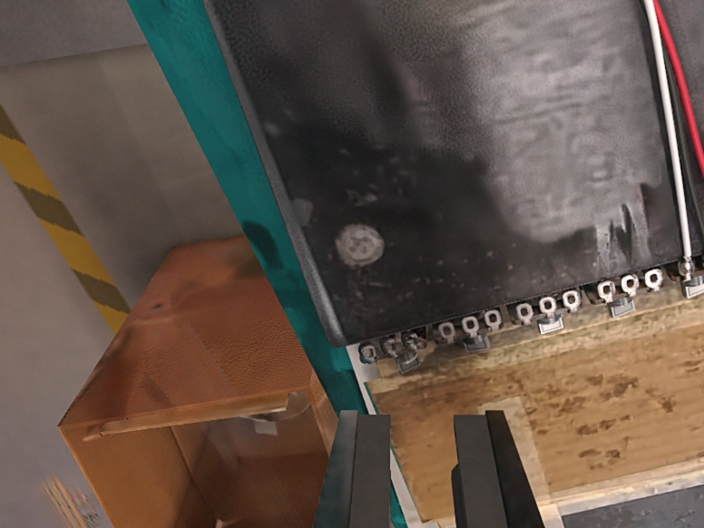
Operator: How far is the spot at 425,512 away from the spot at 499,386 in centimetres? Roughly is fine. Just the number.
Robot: 5
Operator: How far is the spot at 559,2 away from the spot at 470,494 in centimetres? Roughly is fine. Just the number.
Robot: 9
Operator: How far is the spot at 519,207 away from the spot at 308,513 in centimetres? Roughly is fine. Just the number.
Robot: 79
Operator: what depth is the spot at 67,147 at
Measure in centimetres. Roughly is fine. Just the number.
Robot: 99
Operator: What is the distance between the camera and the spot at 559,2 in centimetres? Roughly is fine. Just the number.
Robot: 12
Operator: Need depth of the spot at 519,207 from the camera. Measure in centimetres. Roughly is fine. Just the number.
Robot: 13
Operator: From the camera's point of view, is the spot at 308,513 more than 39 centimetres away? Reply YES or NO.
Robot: YES.
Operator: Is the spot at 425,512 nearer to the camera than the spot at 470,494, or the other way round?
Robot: spot at 470,494
